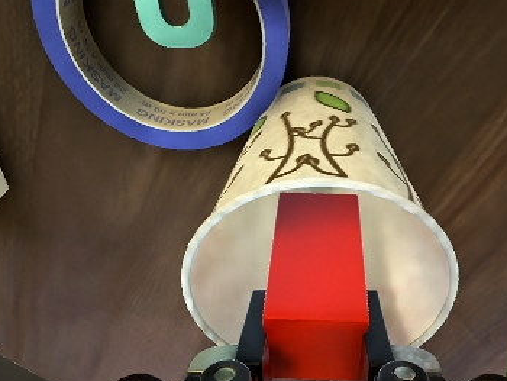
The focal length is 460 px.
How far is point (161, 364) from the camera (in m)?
0.361
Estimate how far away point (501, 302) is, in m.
0.318
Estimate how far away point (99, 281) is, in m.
0.302
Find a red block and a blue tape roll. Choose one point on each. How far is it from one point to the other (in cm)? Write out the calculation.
Red block: at (319, 261), depth: about 14.0 cm
Blue tape roll: at (165, 120), depth: about 21.2 cm
Gap across the image: about 9.4 cm
Depth gap = 21.2 - 14.0 = 7.2 cm
Straight-line distance = sqrt(gap across the image^2 + depth gap^2) = sqrt(9.4^2 + 7.2^2) = 11.8 cm
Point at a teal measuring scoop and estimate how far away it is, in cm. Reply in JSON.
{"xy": [199, 23], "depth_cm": 13.4}
